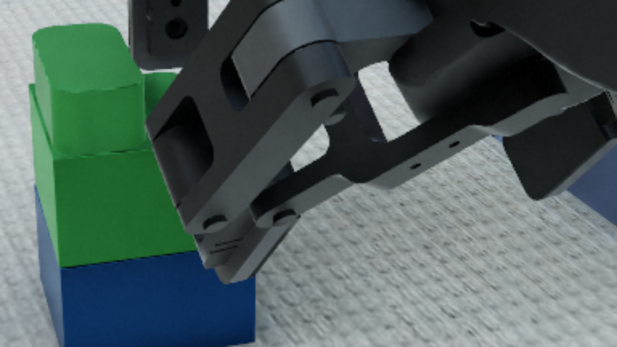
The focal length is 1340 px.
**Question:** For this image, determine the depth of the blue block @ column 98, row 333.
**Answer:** 42.5 cm

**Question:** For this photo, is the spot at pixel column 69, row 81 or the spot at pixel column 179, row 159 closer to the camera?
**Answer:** The spot at pixel column 179, row 159

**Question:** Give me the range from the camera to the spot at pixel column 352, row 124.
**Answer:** 26.5 cm

